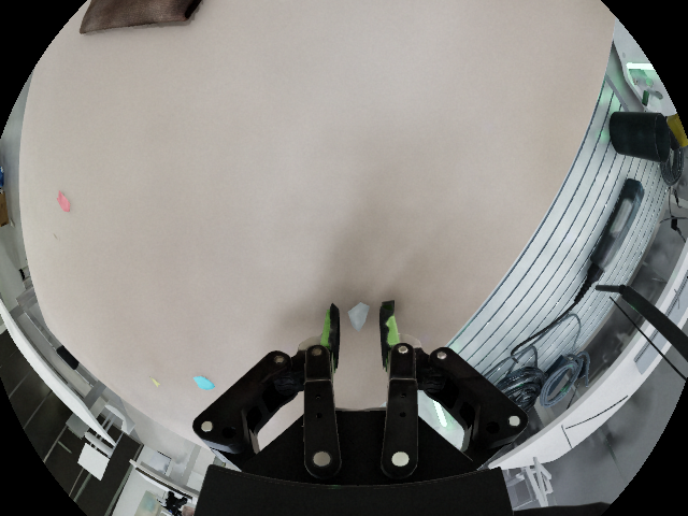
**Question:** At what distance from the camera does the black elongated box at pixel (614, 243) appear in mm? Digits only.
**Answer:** 240

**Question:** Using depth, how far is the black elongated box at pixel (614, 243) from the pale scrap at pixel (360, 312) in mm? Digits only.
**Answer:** 448

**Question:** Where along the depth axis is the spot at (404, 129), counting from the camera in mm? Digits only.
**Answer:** 121

